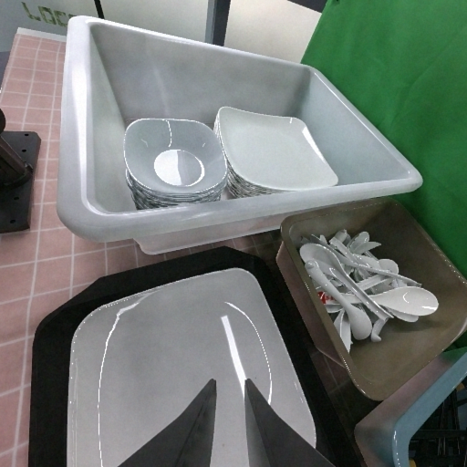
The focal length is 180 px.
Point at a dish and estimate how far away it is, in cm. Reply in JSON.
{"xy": [173, 171], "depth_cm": 25.3}
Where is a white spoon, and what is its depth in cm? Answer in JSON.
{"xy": [324, 259], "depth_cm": 27.6}
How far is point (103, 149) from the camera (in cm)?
20.8
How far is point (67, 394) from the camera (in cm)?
19.1
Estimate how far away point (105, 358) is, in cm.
20.4
